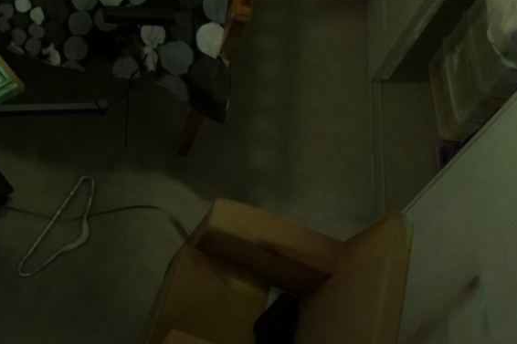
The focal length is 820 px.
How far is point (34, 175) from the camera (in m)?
3.084
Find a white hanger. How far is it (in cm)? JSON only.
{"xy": [84, 236], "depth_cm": 298.2}
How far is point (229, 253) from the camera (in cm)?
254.5
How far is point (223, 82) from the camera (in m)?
2.733
